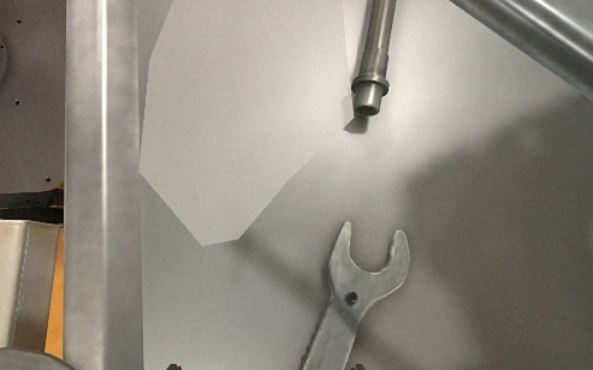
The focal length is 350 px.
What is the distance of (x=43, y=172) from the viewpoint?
720mm

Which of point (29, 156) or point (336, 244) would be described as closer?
point (336, 244)

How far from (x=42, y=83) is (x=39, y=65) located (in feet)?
0.139

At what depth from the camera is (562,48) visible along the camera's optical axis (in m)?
0.112

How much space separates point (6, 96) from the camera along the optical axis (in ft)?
2.430

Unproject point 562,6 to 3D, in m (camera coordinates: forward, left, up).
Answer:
(0.111, -0.079, 0.053)

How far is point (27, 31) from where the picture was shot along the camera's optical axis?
0.771 meters

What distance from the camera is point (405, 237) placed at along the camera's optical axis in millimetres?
281

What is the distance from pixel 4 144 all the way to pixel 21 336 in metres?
0.549

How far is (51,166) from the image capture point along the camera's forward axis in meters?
0.724

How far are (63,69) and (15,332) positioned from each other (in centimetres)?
62.3

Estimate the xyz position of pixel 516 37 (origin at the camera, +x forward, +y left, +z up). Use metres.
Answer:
(0.116, -0.069, 0.046)

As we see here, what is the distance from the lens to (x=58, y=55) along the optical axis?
76.8 centimetres

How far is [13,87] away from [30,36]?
0.393 ft

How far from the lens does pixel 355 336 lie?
0.846ft

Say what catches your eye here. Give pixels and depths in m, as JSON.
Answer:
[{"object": "flat polygonal sheet", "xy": [241, 65], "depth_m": 0.298}, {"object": "metal shaft", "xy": [374, 58], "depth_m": 0.285}]
